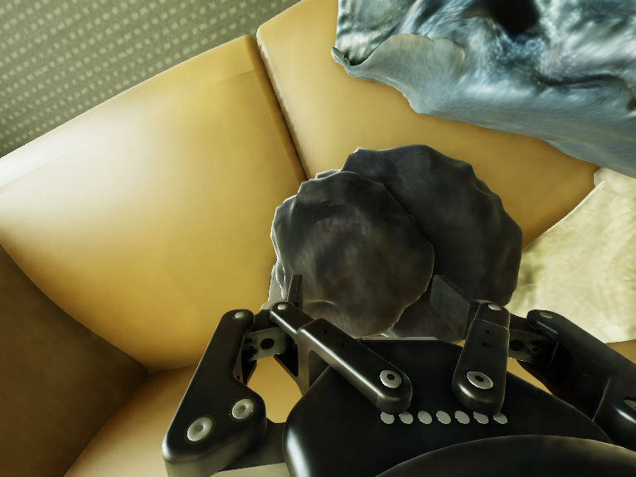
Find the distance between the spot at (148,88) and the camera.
0.307 m
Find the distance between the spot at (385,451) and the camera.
0.054 m
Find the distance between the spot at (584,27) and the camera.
0.161 m
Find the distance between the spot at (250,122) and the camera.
0.314 m
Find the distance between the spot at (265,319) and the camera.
0.108 m
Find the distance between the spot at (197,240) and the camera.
0.369 m
